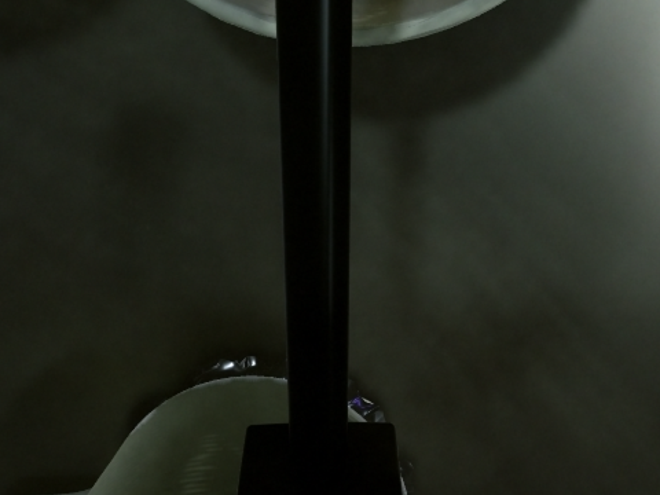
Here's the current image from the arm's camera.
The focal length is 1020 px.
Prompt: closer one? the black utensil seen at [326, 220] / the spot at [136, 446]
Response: The black utensil seen at [326, 220]

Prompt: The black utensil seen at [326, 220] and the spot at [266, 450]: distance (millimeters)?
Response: About 30 millimeters

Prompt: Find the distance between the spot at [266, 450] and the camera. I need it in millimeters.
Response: About 117 millimeters

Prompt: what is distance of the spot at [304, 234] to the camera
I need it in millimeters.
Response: About 104 millimeters

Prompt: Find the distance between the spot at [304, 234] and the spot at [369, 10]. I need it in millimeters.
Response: About 71 millimeters

